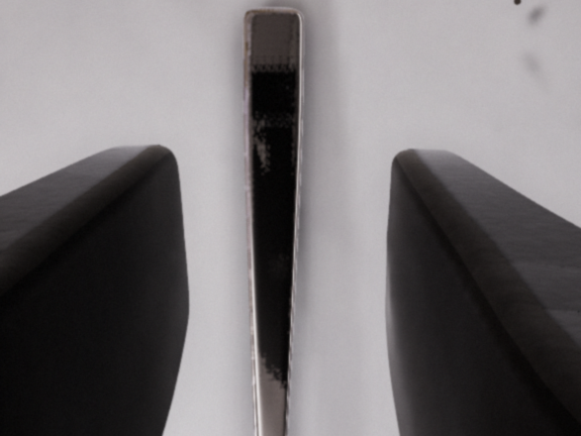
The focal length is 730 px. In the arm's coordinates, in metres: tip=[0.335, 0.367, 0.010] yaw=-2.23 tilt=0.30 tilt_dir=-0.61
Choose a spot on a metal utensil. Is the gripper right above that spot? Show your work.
Metal utensil: pixel (275, 80)
Where the gripper would land: (295, 187)
Gap right in the picture ≈ -0.004 m
Gap up in the picture ≈ 0.016 m
Picture right, in the arm's axes = (cos(yaw), sin(yaw)) = (cos(-2.23), sin(-2.23)) = (-0.612, -0.790)
Picture up, in the arm's axes = (-sin(yaw), cos(yaw)) = (0.790, -0.612)
Move = gap right * picture right + gap up * picture up = -0.004 * (-0.612, -0.790) + 0.016 * (0.790, -0.612) = (0.015, -0.007) m
Target = tip + move = (0.335, 0.367) + (0.015, -0.007) = (0.350, 0.360) m
Length of the move = sqrt(0.015^2 + (-0.007)^2) = 0.017 m
Lined up (within 0.02 m)? 0.017 < 0.02, so yes
